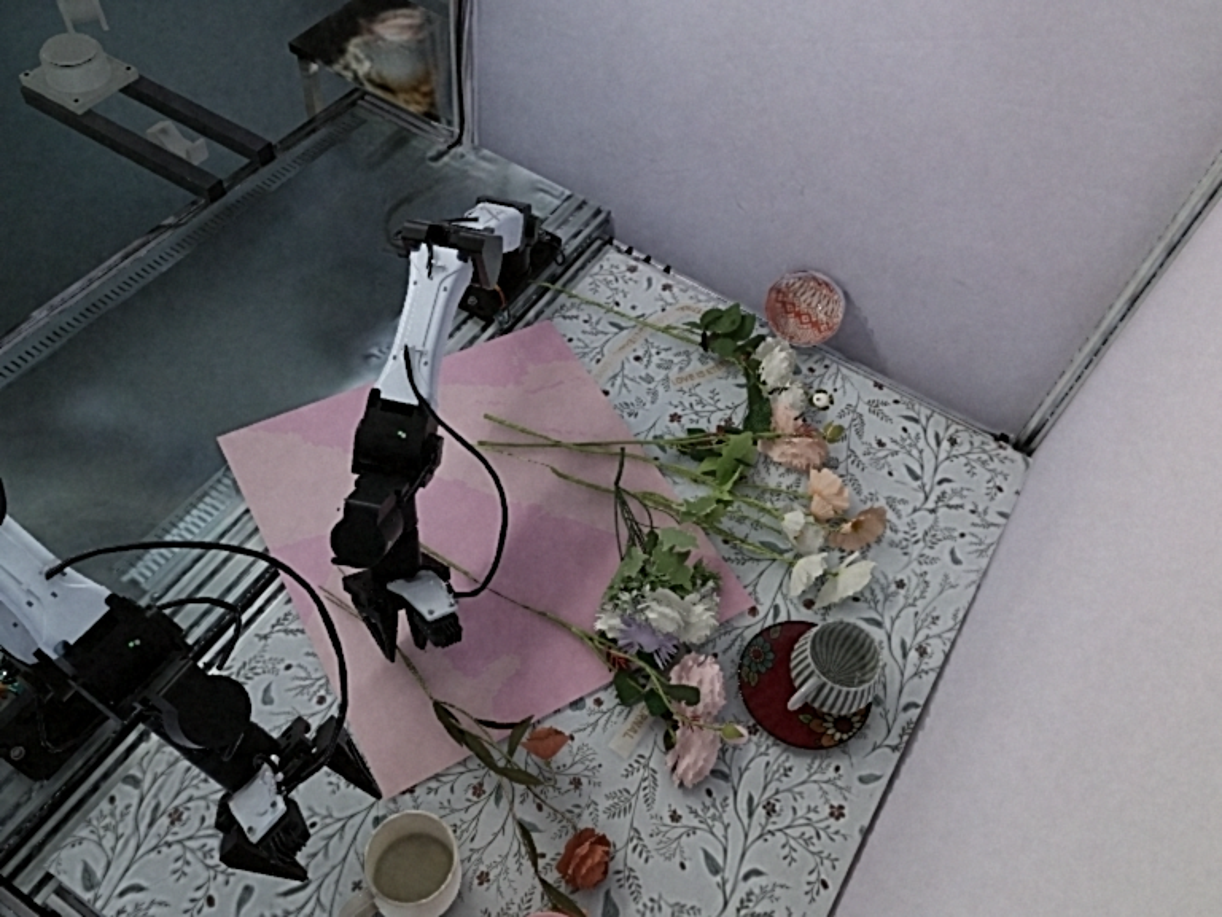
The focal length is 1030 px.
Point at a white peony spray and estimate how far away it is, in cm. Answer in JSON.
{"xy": [774, 360], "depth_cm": 144.2}
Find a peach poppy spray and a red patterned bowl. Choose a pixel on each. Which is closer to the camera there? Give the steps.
Peach poppy spray: pixel (823, 494), depth ≈ 134.4 cm
Red patterned bowl: pixel (810, 296), depth ≈ 155.1 cm
Compare the depths: 134.4 < 155.1
Closer to the camera: peach poppy spray
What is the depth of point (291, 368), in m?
1.416
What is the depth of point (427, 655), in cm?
119.7
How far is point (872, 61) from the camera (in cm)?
125.0
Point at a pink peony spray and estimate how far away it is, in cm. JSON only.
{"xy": [692, 693], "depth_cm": 112.1}
